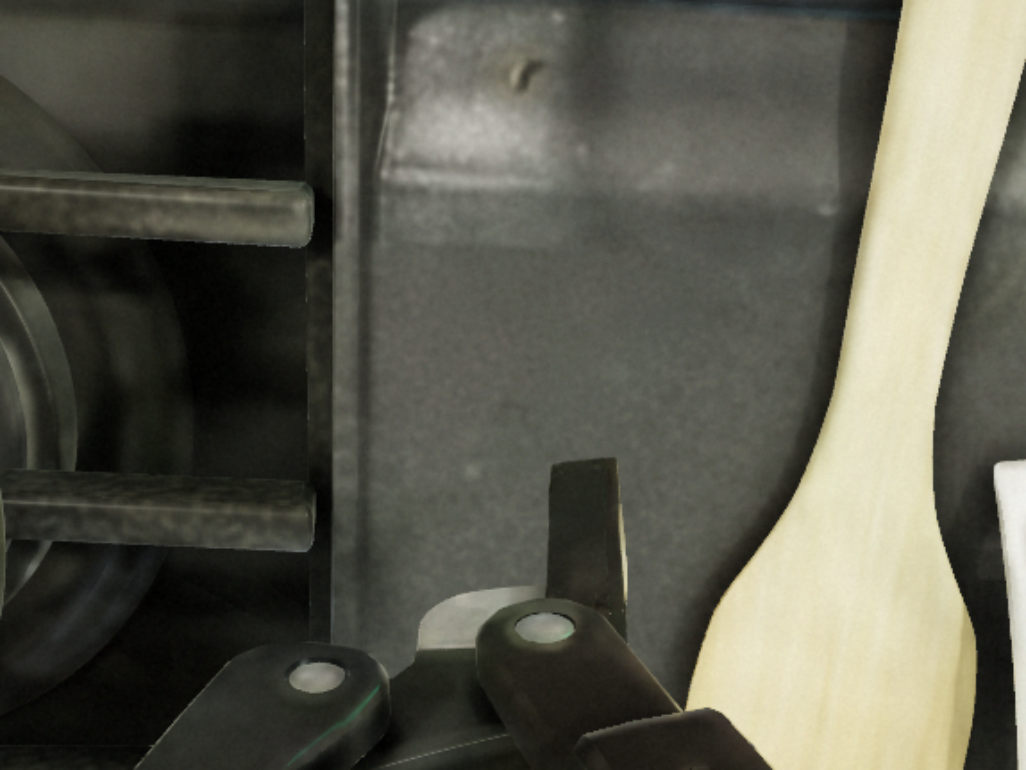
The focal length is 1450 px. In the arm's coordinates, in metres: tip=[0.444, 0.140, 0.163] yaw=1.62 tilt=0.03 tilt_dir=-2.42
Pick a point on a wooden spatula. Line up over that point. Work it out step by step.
Wooden spatula: at (824, 645)
Where the gripper would land: (724, 300)
Gap right in the picture ≈ 0.020 m
Gap up in the picture ≈ -0.068 m
Picture right, in the arm's axes = (cos(yaw), sin(yaw)) = (cos(1.62), sin(1.62)) = (-0.049, 0.999)
Picture up, in the arm's axes = (-sin(yaw), cos(yaw)) = (-0.999, -0.049)
Move = gap right * picture right + gap up * picture up = 0.020 * (-0.049, 0.999) + (-0.068) * (-0.999, -0.049) = (0.067, 0.023) m
Target = tip + move = (0.444, 0.140) + (0.067, 0.023) = (0.511, 0.163) m
Length of the move = sqrt(0.067^2 + 0.023^2) = 0.071 m
Lined up before moving (within 0.02 m)? 0.071 >= 0.02, so no
